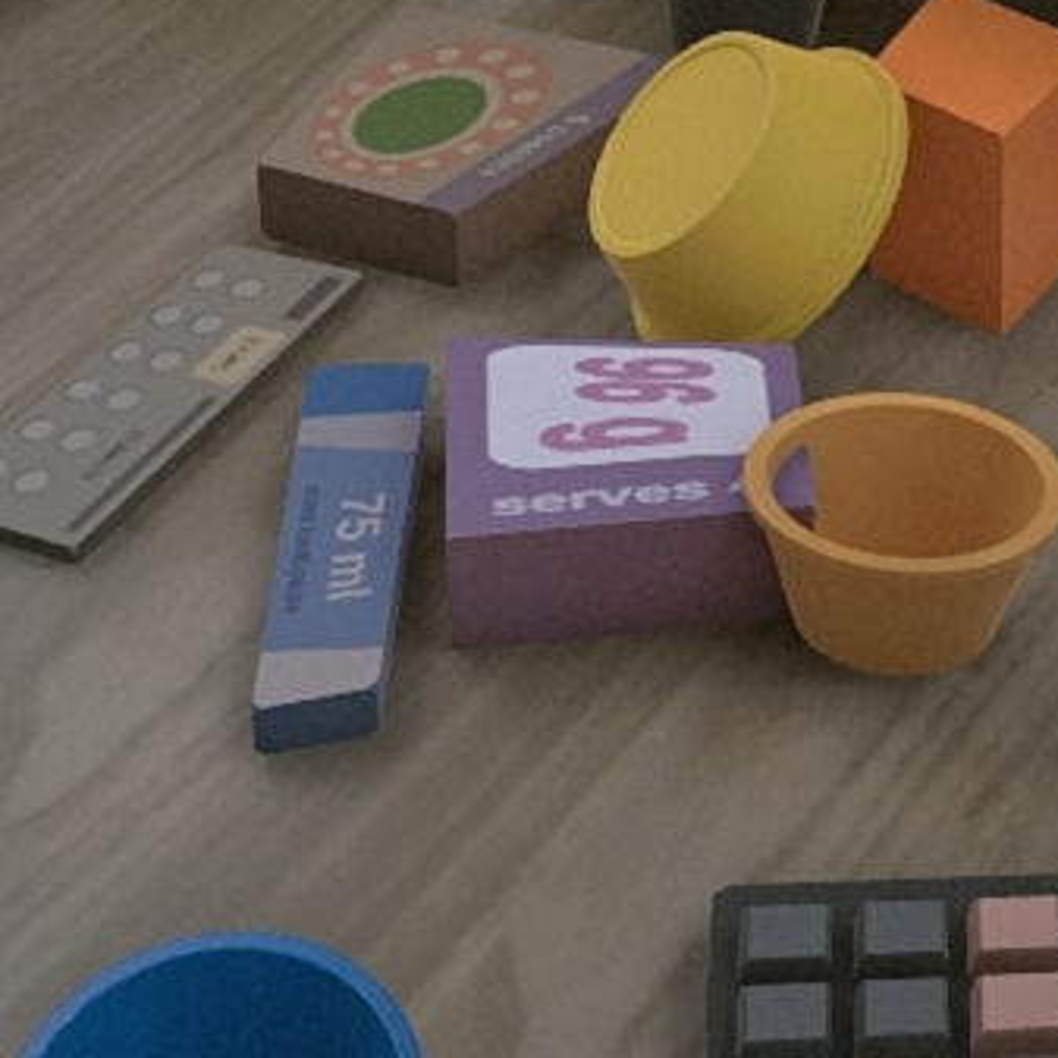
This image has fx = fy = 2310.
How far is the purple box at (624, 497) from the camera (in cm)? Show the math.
Actual size ≈ 7.0 cm
Edges: (624, 339), (624, 634)
Size in the image = 634 − 339 = 295 px
Depth = focal length × actual size ÷ size in the image = 2310 × 7.0 ÷ 295 = 54.8 cm
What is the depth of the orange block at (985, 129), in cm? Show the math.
Actual size ≈ 8.7 cm
Edges: (979, 326), (990, 3)
Size in the image = √((990 − 979)² + (326 − 3)²) = 323 px
Depth = focal length × actual size ÷ size in the image = 2310 × 8.7 ÷ 323 = 62.2 cm
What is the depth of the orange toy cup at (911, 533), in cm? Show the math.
Actual size ≈ 6.5 cm
Edges: (756, 436), (1010, 596)
Size in the image = √((1010 − 756)² + (596 − 436)²) = 300 px
Depth = focal length × actual size ÷ size in the image = 2310 × 6.5 ÷ 300 = 50.0 cm
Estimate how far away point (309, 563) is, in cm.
51.6
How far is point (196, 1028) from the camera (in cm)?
41.0
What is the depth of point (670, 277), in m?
0.556
